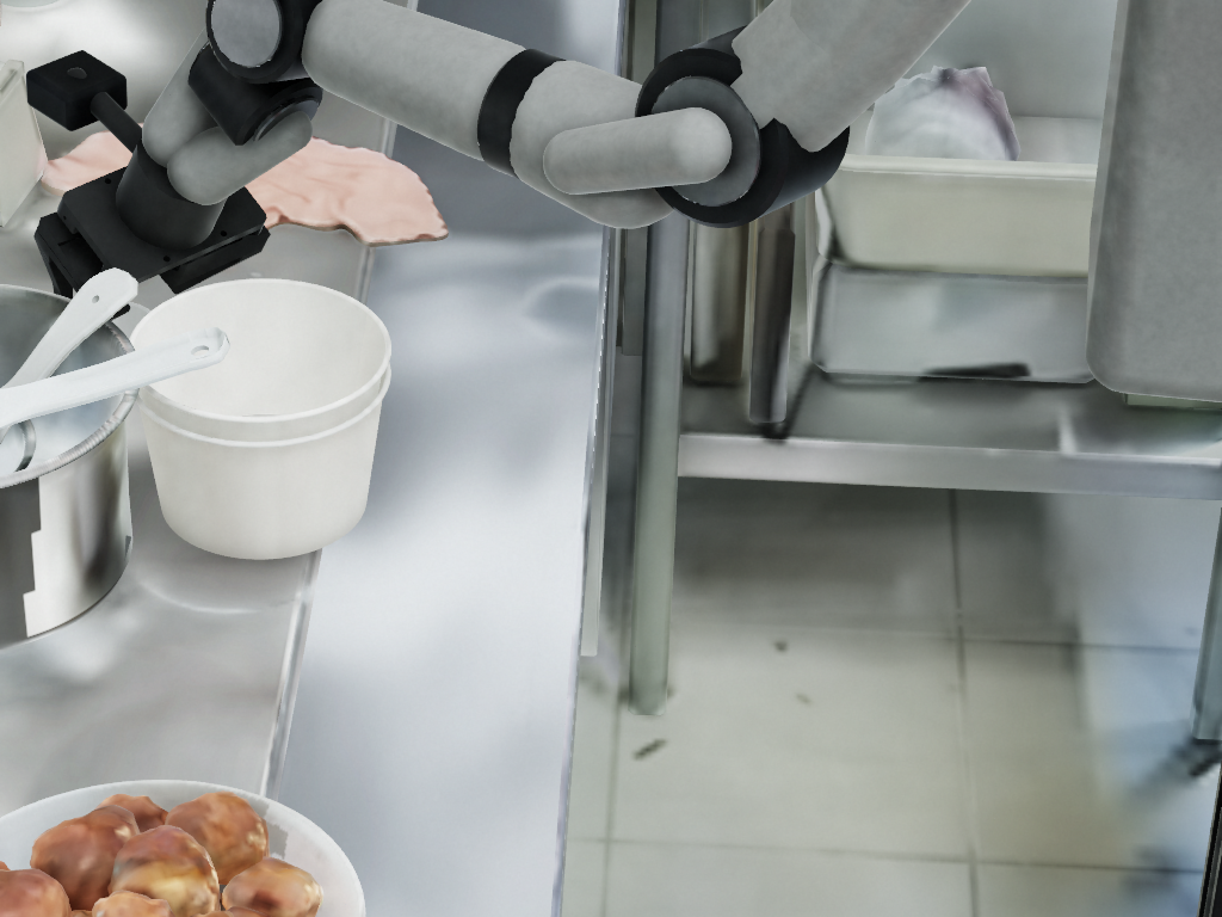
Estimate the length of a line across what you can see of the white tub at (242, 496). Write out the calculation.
Real span ≈ 11.7 cm
Edge pixels: (155, 479), (373, 456)
Apparent span = √((373 - 155)² + (479 - 456)²) = 219 px
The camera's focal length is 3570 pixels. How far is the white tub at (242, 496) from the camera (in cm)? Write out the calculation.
Distance from the camera = focal length × real span / apparent span = 3570 × 11.7 / 219 = 190.7 cm
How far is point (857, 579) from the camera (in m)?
3.292
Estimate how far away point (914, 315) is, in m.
2.982
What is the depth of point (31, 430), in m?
1.896
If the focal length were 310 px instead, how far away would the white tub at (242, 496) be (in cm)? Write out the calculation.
Distance from the camera = focal length × real span / apparent span = 310 × 11.7 / 219 = 16.6 cm
